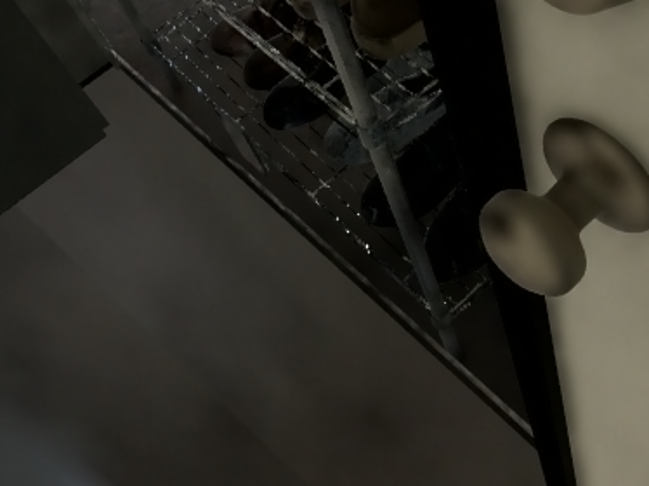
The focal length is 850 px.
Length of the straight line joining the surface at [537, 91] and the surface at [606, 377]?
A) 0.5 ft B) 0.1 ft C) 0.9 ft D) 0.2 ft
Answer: C
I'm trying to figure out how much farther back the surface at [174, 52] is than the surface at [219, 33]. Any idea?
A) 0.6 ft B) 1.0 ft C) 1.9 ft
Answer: B
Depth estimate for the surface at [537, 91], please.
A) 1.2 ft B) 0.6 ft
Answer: A
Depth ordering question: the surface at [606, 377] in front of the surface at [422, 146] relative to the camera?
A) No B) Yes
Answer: B
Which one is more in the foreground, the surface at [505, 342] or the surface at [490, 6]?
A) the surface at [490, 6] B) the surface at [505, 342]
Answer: A
